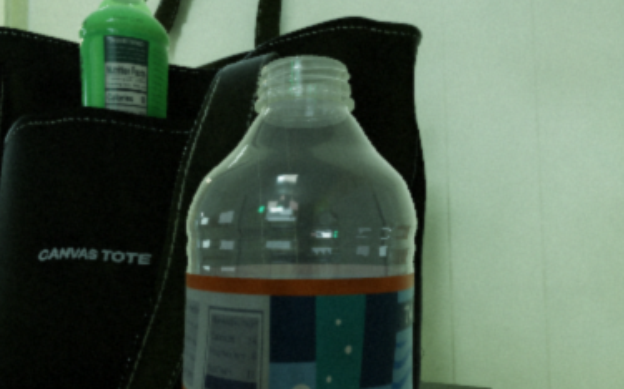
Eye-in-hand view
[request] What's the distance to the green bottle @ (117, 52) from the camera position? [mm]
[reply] 323 mm
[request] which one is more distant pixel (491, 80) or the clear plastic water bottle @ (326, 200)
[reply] pixel (491, 80)
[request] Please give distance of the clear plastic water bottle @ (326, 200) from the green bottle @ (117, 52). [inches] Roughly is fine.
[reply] 11 in
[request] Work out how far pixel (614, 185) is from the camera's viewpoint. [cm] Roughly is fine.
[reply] 47 cm
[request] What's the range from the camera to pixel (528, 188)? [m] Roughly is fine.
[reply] 0.49 m
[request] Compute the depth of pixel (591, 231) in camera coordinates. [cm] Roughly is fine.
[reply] 47 cm
